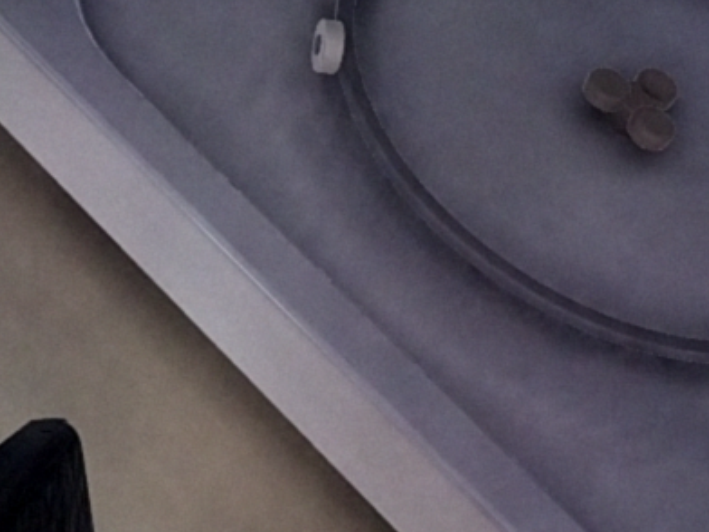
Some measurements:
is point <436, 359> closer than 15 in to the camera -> yep
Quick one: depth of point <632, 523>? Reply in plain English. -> Point <632, 523> is at a depth of 10.1 in.
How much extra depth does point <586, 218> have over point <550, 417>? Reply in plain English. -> Seen from the camera, point <586, 218> lies further off than point <550, 417> by about 1.9 in.
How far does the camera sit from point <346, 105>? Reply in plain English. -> From the look of it, point <346, 105> is 12.3 in from the camera.
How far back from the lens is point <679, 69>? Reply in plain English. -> The distance between the lens and point <679, 69> is 14.2 in.
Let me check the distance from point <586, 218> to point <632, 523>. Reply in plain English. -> In the real scene, point <586, 218> and point <632, 523> are separated by 3.4 in, point to point.
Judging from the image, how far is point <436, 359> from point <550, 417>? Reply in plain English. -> In the real scene, point <436, 359> and point <550, 417> are separated by 1.1 in, point to point.
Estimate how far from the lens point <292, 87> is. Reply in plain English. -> Point <292, 87> is at a depth of 12.1 in.
